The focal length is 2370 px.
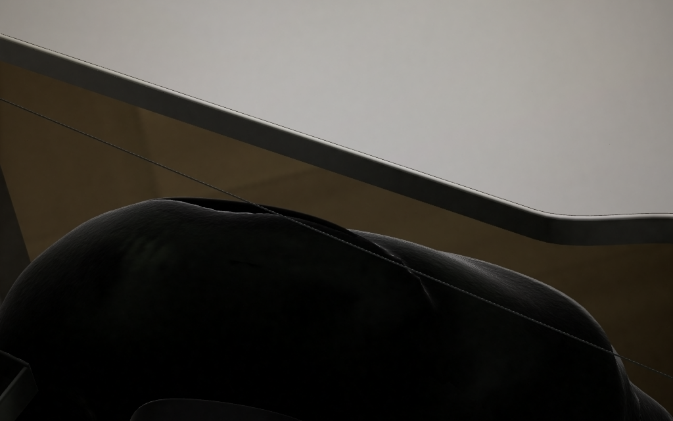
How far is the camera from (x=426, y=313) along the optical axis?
3.100ft

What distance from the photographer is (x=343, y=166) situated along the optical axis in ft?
4.221

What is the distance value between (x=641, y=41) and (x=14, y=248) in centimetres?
51.2

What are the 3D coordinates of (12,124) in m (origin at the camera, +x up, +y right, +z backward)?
(0.084, -0.315, -2.305)

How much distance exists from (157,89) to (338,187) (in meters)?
0.900

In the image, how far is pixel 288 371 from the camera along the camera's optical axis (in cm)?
94.3

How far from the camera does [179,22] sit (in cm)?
135.0

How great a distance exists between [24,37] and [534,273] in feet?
2.830

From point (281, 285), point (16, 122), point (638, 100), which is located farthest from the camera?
point (16, 122)

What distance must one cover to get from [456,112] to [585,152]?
7.6cm

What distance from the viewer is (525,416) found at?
96.4 cm

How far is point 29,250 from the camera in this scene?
2201mm

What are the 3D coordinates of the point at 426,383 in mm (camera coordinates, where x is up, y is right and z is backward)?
(-69, 36, -945)

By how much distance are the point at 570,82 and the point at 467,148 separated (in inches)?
2.84

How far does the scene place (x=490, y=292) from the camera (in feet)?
3.214

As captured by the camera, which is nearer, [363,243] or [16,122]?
[363,243]

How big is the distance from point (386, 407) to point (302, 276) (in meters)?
0.062

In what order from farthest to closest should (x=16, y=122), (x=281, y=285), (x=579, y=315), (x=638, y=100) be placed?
(x=16, y=122)
(x=638, y=100)
(x=579, y=315)
(x=281, y=285)

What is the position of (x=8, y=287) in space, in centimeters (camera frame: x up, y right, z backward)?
(-5.3, -22.5, -162.5)

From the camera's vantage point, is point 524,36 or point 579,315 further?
point 524,36

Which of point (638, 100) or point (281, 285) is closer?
point (281, 285)

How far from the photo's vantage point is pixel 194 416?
0.931 metres

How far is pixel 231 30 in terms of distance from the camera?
1.341 meters
